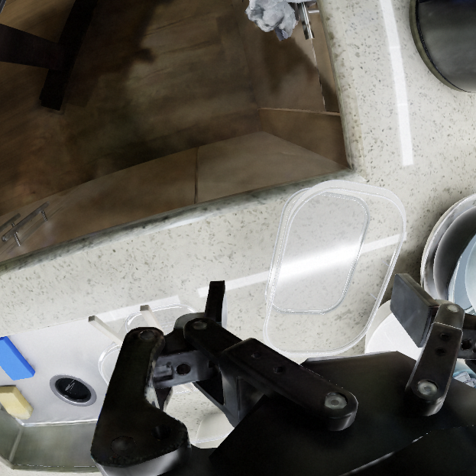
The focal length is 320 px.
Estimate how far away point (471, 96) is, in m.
0.308
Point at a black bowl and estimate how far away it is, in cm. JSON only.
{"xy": [463, 225], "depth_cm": 32.1}
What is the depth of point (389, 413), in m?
0.070
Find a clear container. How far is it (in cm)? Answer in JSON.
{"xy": [335, 305], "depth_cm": 39.6}
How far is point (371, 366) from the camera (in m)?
0.088
